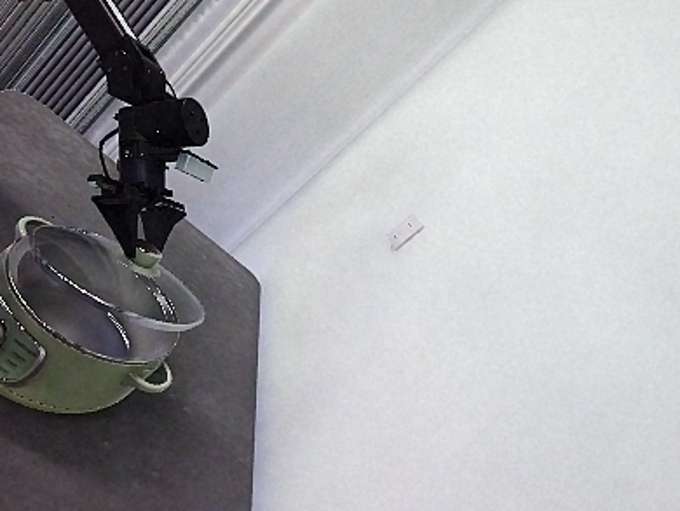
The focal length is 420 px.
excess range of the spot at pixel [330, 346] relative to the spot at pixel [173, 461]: 23 centimetres.
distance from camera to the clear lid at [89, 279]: 54 centimetres.
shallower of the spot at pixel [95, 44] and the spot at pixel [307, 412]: The spot at pixel [95, 44].
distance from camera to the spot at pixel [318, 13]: 166 centimetres.
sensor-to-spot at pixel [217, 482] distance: 72 centimetres.
